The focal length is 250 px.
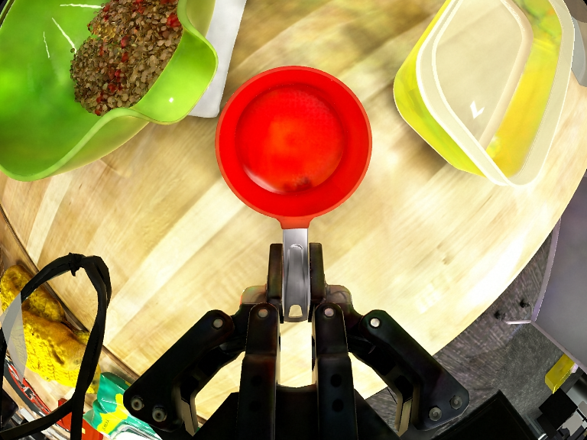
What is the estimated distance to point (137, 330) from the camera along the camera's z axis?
0.673ft

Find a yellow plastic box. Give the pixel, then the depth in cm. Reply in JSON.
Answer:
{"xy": [482, 53], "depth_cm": 14.3}

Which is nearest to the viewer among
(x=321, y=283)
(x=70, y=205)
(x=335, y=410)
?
(x=335, y=410)

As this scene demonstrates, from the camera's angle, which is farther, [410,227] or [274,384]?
[410,227]

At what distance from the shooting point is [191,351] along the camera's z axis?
81 mm

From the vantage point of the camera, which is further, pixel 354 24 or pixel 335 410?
pixel 354 24

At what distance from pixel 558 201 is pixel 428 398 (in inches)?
12.56

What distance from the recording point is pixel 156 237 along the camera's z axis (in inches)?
7.11

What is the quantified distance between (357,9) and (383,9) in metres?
0.02

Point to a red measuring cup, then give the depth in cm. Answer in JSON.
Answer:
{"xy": [292, 160], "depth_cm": 14.4}

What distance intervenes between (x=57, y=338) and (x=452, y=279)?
1.374 ft

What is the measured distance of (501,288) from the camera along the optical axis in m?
0.21

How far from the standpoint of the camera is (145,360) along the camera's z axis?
0.711 ft

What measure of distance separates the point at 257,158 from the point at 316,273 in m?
0.07

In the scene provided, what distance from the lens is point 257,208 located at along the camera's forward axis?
119 millimetres

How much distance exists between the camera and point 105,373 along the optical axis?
20.3cm

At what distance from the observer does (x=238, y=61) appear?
0.491ft

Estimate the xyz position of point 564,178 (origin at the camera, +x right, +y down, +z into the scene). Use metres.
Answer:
(0.340, -0.052, 0.178)

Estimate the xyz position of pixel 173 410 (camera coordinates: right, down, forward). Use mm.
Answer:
(-42, 66, 62)
